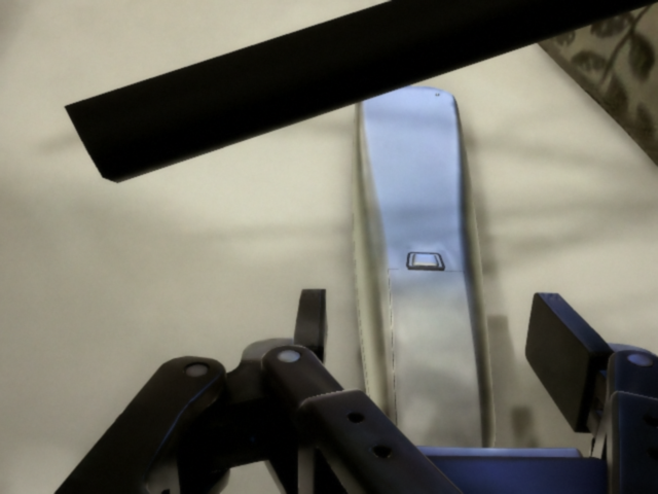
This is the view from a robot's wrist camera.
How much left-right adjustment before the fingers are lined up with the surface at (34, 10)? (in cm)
18.3 centimeters to the left

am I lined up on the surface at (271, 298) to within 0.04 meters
No

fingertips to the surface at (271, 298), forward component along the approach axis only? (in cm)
3.2 centimeters

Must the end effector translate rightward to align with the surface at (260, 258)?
No

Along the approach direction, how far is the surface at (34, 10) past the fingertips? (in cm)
16.2 centimeters

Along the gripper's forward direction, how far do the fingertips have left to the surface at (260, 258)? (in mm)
46 millimeters

